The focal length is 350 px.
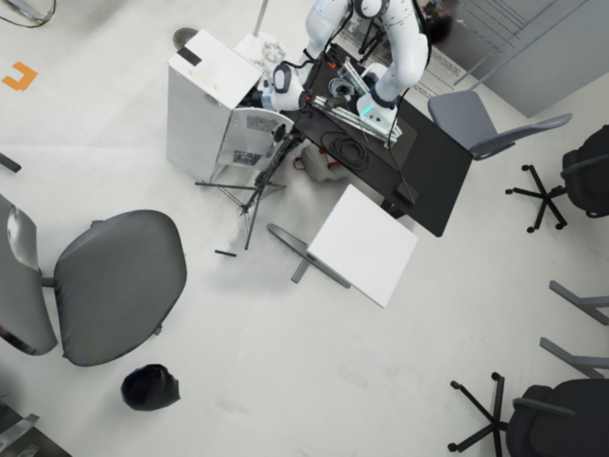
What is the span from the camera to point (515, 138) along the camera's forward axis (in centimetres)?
210.1

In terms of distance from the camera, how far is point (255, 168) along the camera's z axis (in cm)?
186.9

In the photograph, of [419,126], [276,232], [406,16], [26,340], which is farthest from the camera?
[276,232]

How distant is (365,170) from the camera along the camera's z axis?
172.3 centimetres

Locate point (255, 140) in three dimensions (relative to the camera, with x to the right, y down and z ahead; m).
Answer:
(-0.221, -0.401, 1.599)

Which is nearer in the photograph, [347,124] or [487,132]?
[347,124]

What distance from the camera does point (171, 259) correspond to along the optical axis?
148.4 centimetres

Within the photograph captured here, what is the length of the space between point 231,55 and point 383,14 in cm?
62.2

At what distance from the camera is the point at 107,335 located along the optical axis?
132.3cm

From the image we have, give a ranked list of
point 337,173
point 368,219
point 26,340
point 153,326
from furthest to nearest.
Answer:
1. point 337,173
2. point 368,219
3. point 153,326
4. point 26,340

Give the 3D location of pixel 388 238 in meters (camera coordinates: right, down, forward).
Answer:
(0.406, 0.050, 1.732)

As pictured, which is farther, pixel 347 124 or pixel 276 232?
pixel 276 232

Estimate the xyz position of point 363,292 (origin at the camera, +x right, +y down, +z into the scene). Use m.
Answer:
(0.268, 0.289, 1.609)

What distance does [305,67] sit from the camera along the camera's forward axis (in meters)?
1.460

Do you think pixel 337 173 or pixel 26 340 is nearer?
pixel 26 340

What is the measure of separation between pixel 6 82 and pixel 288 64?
5.476 feet

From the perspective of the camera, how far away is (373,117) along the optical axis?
169.0cm

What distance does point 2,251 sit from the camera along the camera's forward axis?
989 millimetres

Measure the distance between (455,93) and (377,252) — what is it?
4.826 ft

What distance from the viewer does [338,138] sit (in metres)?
1.691

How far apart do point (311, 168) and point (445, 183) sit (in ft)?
2.849

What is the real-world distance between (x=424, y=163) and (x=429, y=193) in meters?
0.168

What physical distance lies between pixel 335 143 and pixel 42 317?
135.1 cm
